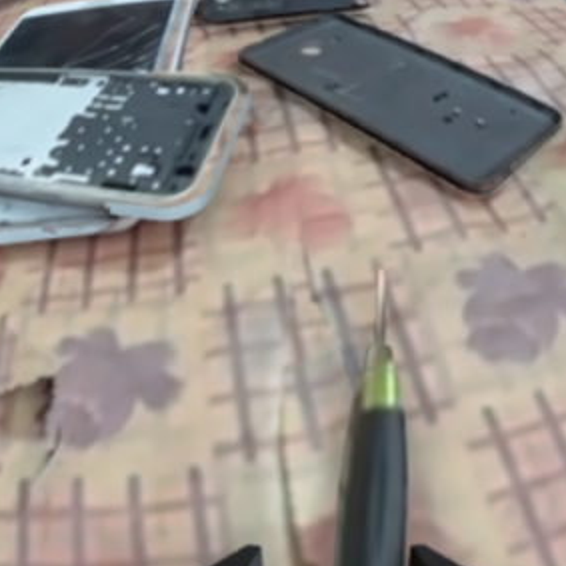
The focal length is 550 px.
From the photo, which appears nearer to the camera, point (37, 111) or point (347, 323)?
point (347, 323)

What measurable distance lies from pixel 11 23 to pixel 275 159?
0.773ft

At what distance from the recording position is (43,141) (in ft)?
0.590

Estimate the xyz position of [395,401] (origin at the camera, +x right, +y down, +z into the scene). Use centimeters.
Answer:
(2.3, 2.5, 11.3)

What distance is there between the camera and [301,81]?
0.212 m

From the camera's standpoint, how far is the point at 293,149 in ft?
0.609

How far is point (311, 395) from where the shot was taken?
128 mm

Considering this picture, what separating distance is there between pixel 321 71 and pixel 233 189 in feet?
0.257

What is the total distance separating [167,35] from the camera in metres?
0.238

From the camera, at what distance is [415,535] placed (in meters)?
0.105

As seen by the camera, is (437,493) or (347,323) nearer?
(437,493)

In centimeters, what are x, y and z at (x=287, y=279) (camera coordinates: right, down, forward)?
(0.1, -0.1, 15.0)

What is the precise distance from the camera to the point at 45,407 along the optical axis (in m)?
0.130

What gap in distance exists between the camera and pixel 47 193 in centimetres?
15.8

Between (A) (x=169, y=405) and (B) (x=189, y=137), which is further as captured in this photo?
(B) (x=189, y=137)

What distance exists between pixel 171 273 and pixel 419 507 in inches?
3.58

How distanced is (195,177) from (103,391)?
6.8cm
